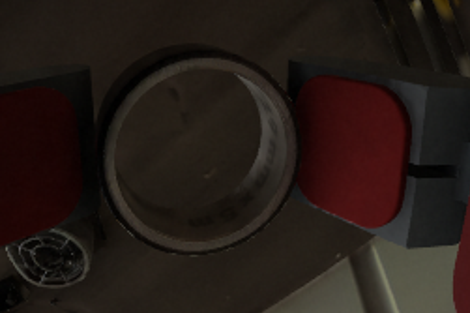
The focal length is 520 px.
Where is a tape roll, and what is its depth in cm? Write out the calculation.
Position in the image: (225, 216)
Edges: (198, 43), (198, 254)
Span in pixels = 254 - 43 = 211 px
Actual span ≈ 4.8 cm
Distance = focal length * actual span / span in pixels = 520 * 4.8 / 211 = 11.8 cm
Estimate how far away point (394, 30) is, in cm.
18.6
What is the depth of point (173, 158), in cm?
23.6
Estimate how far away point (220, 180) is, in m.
0.242
